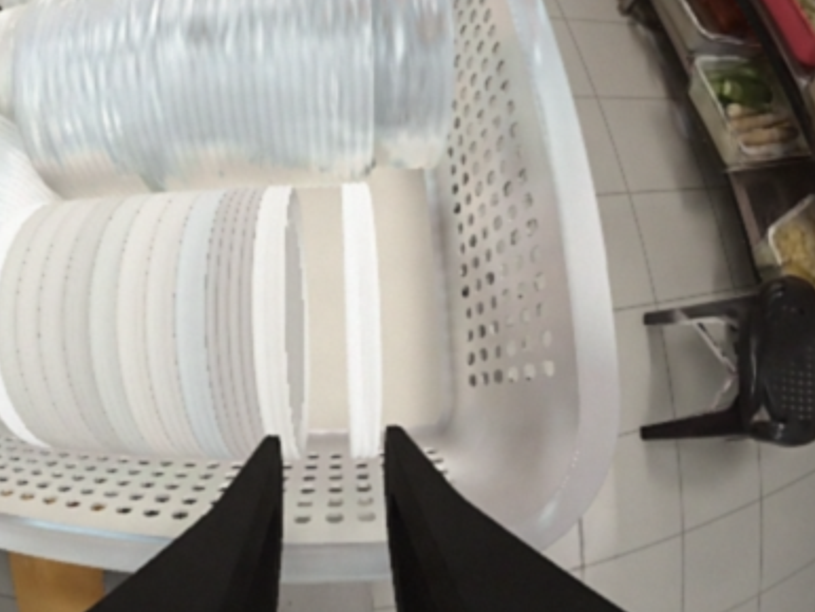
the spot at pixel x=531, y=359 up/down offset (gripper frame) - down 37 mm
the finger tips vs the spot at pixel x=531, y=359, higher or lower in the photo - lower
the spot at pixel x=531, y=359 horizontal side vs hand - right
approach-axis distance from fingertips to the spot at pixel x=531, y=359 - 83 mm
